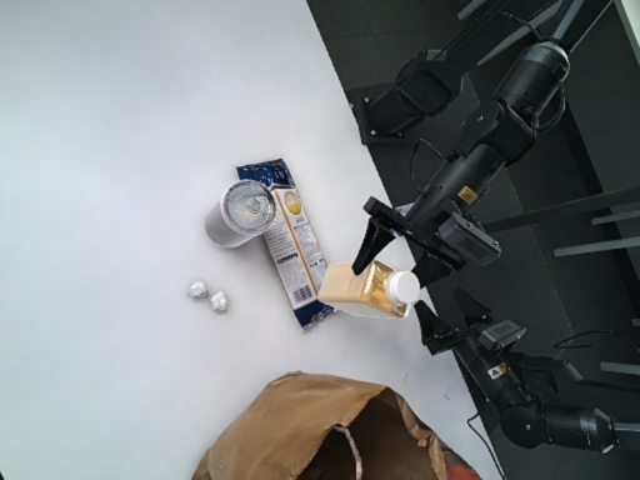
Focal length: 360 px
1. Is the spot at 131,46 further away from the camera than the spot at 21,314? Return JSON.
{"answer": true}
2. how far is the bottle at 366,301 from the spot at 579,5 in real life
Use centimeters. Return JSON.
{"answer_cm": 40.1}
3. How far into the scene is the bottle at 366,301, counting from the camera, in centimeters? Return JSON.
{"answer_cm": 43.9}
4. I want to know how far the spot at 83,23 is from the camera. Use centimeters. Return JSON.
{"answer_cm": 52.6}
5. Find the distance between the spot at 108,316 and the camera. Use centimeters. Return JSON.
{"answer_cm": 47.8}
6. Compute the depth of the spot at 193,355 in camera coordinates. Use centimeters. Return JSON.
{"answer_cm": 52.0}
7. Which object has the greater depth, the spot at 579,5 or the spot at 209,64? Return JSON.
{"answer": "spot at 209,64"}
